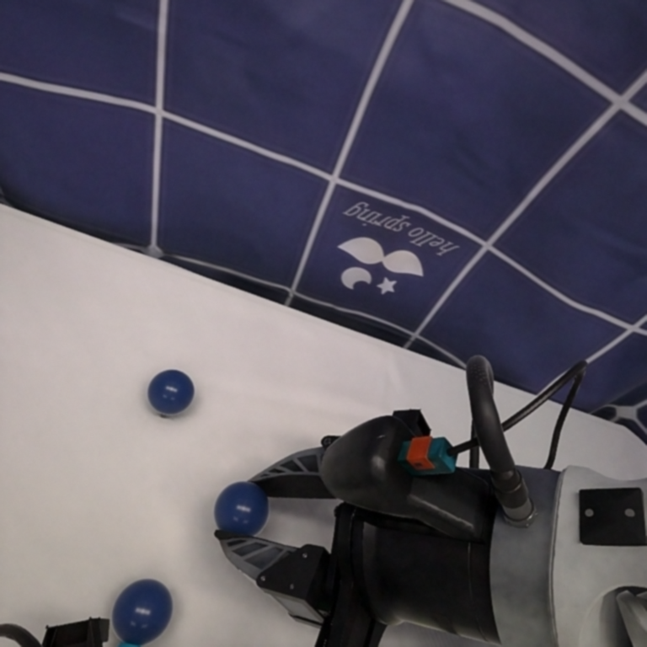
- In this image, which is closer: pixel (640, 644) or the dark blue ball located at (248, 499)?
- pixel (640, 644)
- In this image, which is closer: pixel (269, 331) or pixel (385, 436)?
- pixel (385, 436)
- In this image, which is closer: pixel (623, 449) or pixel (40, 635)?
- pixel (40, 635)
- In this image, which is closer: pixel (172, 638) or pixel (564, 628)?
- pixel (564, 628)
